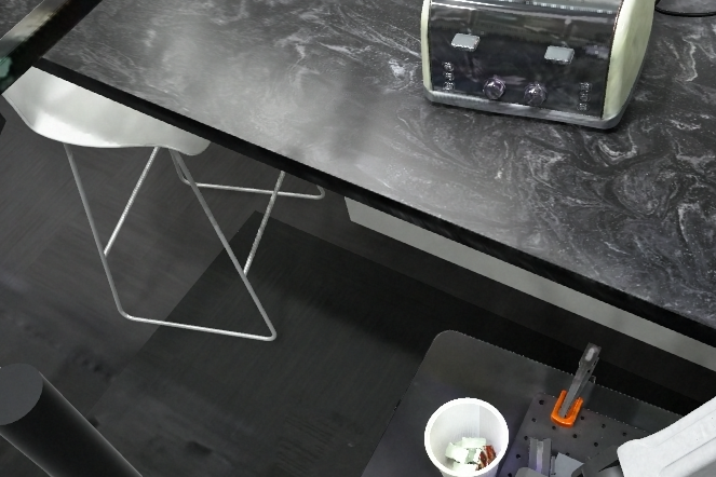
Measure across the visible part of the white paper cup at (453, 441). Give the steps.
Physical size ≈ 8.7 cm
Endpoints: (425, 430), (500, 459)
Size in pixels = sqrt((500 - 425)^2 + (459 - 430)^2) = 80 px
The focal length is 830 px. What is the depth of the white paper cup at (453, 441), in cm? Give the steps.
Distance = focal length * physical size / size in pixels = 830 * 8.7 / 80 = 90.3 cm
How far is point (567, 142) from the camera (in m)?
1.128
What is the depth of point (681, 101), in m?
1.138
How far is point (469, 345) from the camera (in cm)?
108.1
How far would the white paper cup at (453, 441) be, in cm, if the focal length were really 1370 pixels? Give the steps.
Distance = focal length * physical size / size in pixels = 1370 * 8.7 / 80 = 149.0 cm
